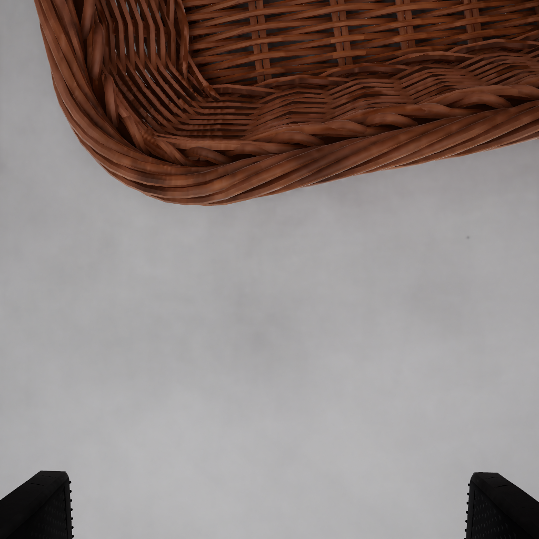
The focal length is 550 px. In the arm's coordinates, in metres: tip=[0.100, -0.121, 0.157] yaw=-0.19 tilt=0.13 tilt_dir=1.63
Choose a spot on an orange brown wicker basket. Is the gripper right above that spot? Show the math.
Orange brown wicker basket: at (159, 117)
Spot straight below the gripper: (274, 368)
Error right in the image ≈ -0.035 m
Error up in the image ≈ 0.090 m
Image right, in the arm's axes = (cos(yaw), sin(yaw)) = (cos(-0.19), sin(-0.19)) = (0.982, -0.189)
Image up, in the arm's axes = (-sin(yaw), cos(yaw)) = (0.189, 0.982)
Move = error right × image right + error up × image up = -0.035 × (0.982, -0.189) + 0.090 × (0.189, 0.982) = (-0.017, 0.095) m
Goal = tip + move = (0.100, -0.121) + (-0.017, 0.095) = (0.083, -0.026) m
Length of the move = √((-0.017)² + 0.095²) = 0.097 m
Lined up (within 0.02 m)? 0.097 ≥ 0.02, so no
